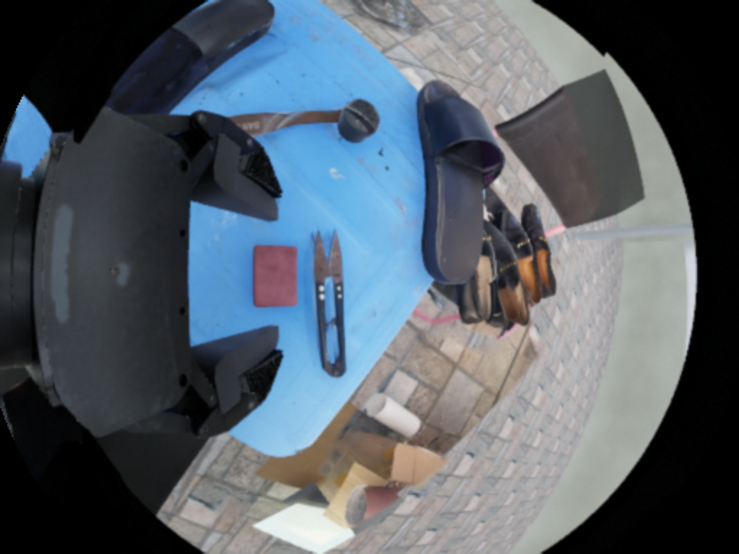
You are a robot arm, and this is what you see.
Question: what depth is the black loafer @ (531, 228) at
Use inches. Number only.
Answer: 26.6

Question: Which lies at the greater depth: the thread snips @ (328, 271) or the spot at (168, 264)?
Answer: thread snips @ (328, 271)

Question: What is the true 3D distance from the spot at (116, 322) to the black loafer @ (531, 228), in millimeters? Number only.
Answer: 840

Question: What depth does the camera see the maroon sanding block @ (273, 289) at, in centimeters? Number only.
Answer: 21.5

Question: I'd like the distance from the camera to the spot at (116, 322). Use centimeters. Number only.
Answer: 4.4

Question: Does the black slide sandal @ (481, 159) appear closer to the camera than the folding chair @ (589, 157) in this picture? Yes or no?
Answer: Yes

